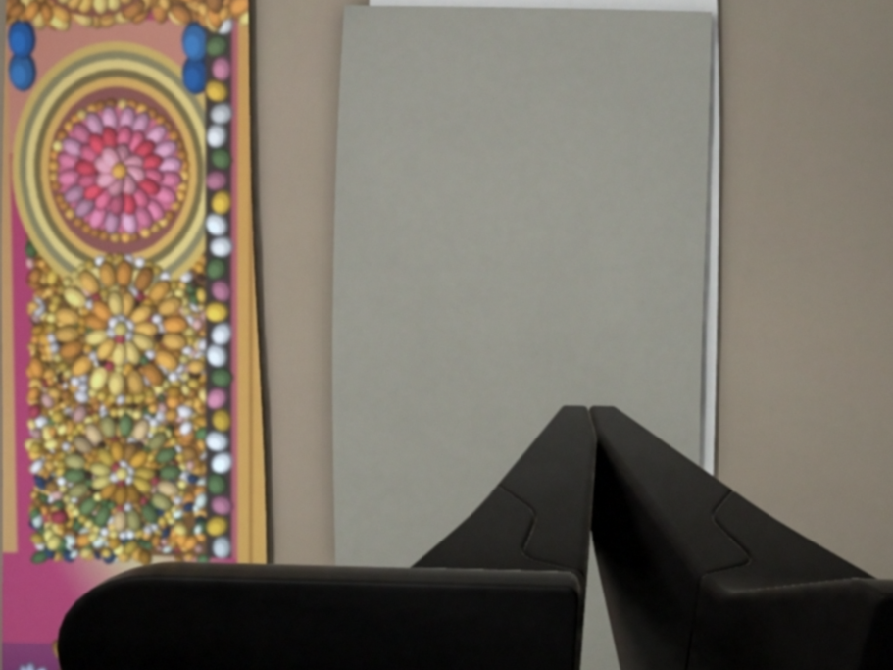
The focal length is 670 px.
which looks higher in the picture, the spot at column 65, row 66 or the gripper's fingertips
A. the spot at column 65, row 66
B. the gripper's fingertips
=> A. the spot at column 65, row 66
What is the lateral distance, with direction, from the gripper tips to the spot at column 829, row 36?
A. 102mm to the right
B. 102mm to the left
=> A. 102mm to the right
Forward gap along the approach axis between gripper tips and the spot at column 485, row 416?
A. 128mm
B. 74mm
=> A. 128mm
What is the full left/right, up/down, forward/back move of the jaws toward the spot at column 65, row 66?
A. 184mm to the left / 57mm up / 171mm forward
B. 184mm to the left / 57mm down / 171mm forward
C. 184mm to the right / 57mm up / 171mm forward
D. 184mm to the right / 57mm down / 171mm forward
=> A. 184mm to the left / 57mm up / 171mm forward
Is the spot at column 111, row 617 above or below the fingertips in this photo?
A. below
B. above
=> A. below
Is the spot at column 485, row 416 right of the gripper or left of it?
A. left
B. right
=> A. left
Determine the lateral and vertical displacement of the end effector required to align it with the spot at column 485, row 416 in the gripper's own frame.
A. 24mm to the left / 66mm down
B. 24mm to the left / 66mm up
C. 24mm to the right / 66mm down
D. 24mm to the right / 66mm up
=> A. 24mm to the left / 66mm down
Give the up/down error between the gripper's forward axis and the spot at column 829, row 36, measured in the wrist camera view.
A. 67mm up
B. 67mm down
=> A. 67mm up
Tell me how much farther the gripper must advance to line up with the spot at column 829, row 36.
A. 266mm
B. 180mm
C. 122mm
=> B. 180mm
